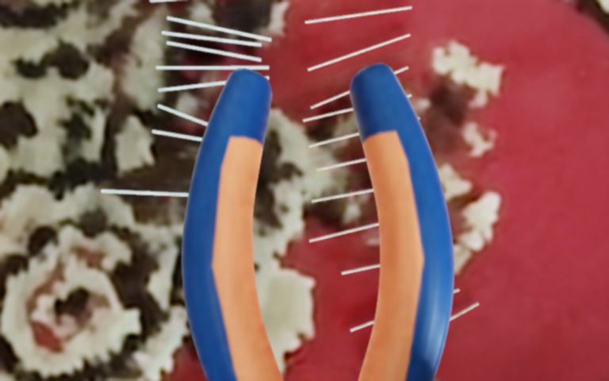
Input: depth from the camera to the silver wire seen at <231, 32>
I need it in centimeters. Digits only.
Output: 13.8
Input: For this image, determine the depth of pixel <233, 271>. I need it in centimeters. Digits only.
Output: 8.1
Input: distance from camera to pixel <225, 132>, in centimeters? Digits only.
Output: 8.4
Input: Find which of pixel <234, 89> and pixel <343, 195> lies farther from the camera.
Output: pixel <343, 195>
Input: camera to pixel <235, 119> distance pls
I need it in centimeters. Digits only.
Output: 8.5
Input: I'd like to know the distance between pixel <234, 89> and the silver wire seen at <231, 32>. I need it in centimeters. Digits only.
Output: 6.2
